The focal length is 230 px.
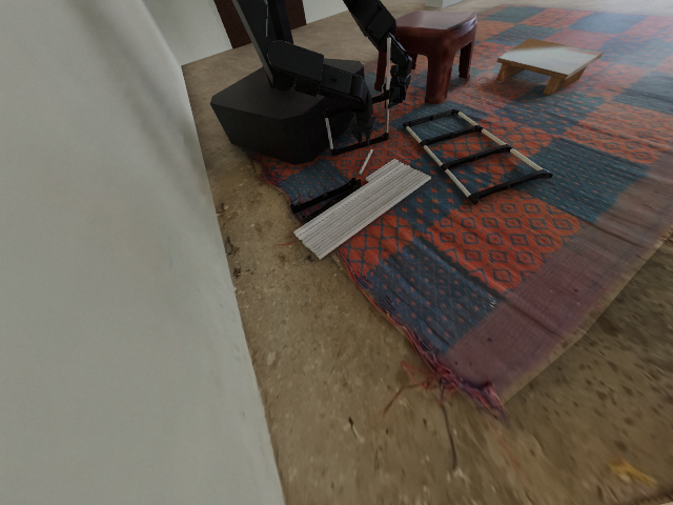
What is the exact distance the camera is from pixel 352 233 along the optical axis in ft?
2.776

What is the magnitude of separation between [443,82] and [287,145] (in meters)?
0.904

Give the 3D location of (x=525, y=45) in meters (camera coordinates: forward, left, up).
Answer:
(1.299, -1.051, 1.151)

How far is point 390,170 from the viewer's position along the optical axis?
101.1 cm

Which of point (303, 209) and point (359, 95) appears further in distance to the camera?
point (303, 209)

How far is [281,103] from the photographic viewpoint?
101.8cm

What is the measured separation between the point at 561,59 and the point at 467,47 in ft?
1.480

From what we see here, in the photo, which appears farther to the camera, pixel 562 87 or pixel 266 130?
pixel 562 87

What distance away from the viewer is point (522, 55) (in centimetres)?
125.7

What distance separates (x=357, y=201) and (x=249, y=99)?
2.381 feet

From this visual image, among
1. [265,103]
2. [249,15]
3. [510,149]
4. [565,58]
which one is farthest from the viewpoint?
[565,58]

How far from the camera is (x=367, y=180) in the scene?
1.014 meters

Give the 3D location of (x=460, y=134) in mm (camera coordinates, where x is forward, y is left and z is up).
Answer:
(1100, -583, 558)

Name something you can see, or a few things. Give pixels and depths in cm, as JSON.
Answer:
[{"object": "low wooden stool", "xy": [559, 64], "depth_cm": 114.1}, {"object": "black crossbar", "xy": [341, 198], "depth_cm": 95.0}, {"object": "maroon plastic stool", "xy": [448, 29], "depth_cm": 109.1}]

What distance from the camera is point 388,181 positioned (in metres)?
0.979

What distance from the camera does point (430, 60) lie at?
1180 millimetres

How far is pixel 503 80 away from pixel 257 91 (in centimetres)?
137.0

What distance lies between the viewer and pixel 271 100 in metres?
1.051
